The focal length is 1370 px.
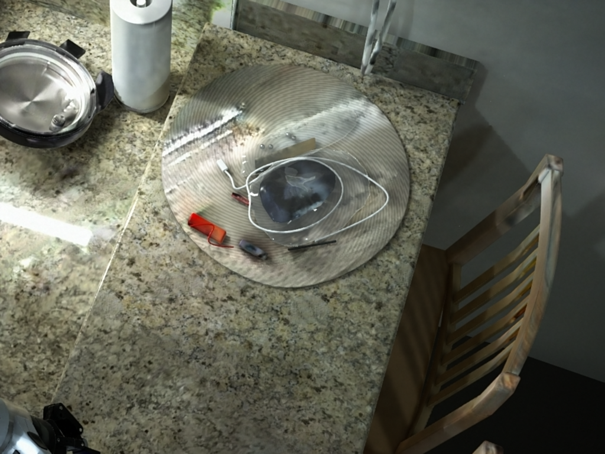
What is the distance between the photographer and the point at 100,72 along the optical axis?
2.64 metres

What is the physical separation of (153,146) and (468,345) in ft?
2.28

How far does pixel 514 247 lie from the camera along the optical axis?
2.99 meters

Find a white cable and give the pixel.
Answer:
(222,164)

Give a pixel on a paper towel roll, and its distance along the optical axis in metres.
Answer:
(136, 89), 2.535 metres

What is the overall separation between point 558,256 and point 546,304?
72.0 cm

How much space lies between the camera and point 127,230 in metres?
2.36

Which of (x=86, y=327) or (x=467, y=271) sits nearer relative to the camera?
(x=86, y=327)

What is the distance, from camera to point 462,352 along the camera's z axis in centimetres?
257.4

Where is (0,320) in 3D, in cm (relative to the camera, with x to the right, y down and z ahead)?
(-52.2, 16.1, 237.9)

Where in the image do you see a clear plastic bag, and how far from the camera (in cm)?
[302, 191], 238.9 cm

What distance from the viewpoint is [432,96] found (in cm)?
255.5

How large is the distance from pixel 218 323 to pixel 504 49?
69.8cm

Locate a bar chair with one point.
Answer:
[401,396]

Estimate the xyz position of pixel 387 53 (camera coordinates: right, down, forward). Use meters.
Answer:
(0.154, -0.316, 2.502)

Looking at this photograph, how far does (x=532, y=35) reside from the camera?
2373 mm

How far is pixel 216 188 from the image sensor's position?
240.9 centimetres

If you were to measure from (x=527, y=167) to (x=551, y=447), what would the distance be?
889 mm

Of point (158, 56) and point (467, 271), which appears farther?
point (467, 271)

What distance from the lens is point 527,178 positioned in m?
2.75

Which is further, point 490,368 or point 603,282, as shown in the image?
point 603,282
